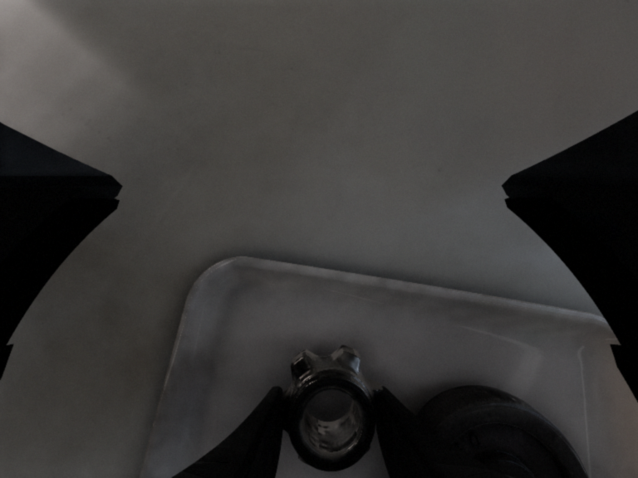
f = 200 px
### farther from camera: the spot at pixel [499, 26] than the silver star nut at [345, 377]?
Yes.

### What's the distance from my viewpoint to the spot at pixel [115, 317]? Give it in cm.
12.3cm.

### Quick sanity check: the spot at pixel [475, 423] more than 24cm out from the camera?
No.

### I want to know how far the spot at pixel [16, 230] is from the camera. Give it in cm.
1.0cm.

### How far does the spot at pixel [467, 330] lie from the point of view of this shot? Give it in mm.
121mm.

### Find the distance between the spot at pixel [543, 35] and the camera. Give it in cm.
16.2cm.

